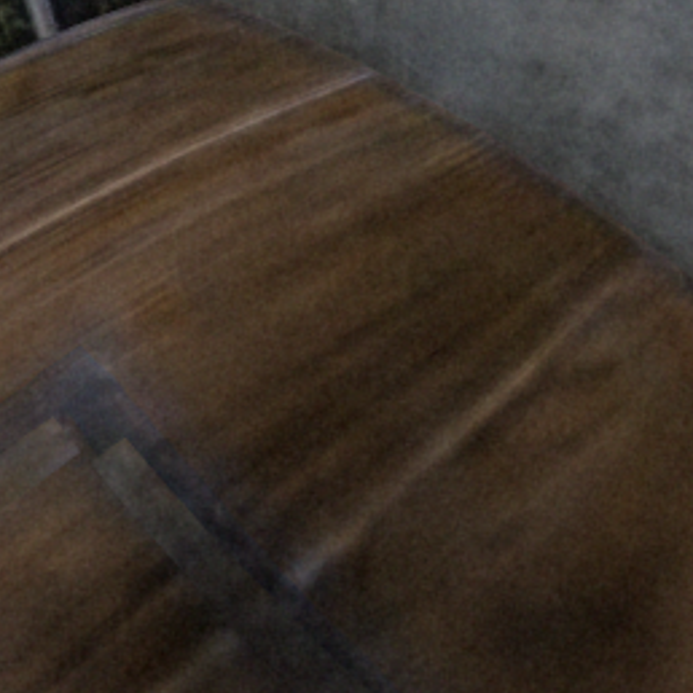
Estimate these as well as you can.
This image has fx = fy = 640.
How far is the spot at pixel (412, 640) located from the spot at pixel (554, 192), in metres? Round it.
0.21 metres
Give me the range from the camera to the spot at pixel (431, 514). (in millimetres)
179 millimetres
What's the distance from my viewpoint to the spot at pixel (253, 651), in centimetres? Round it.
15 centimetres
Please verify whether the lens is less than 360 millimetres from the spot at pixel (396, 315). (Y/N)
Y
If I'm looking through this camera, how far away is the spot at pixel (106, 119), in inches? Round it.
11 inches
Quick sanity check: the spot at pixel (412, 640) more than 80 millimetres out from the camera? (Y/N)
Y
